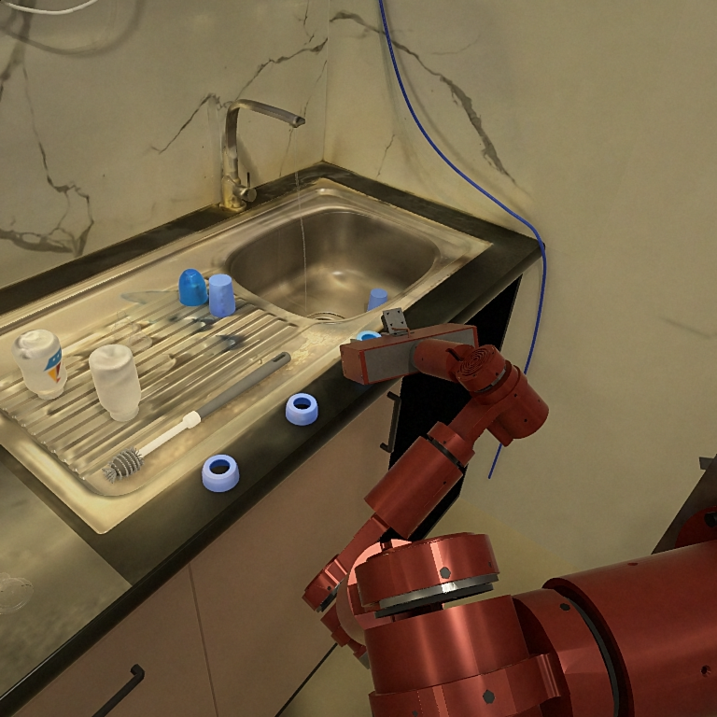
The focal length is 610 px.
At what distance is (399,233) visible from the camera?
1325 millimetres

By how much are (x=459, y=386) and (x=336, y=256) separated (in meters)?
0.486

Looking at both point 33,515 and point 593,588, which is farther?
point 33,515

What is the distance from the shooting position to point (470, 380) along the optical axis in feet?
2.017

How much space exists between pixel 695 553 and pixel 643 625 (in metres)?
0.068

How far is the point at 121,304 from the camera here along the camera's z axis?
1.027 meters

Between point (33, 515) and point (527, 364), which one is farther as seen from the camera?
point (527, 364)

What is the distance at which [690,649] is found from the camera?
0.288 m

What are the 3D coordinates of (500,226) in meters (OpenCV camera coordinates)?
(0.311, -0.289, 1.333)

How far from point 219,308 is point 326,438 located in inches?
12.37

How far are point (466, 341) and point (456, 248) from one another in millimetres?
528

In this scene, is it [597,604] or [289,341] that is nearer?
[597,604]

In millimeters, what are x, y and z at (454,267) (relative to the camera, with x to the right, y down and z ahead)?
(185, -176, 1182)

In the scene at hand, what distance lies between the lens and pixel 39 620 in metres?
0.599

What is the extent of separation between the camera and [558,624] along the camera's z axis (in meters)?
0.292

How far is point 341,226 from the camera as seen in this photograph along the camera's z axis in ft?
4.521

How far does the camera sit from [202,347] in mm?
951
